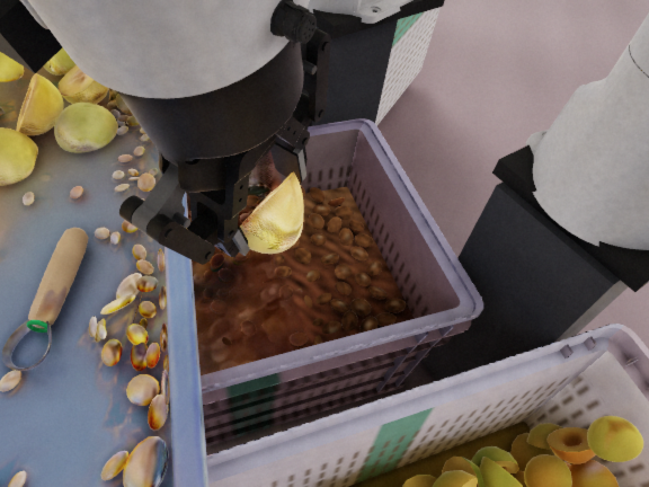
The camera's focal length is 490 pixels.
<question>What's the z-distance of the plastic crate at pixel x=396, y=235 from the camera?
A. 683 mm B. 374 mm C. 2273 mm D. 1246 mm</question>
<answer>A</answer>
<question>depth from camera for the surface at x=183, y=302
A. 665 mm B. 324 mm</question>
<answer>B</answer>
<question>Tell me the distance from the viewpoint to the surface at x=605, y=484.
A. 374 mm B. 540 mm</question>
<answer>B</answer>
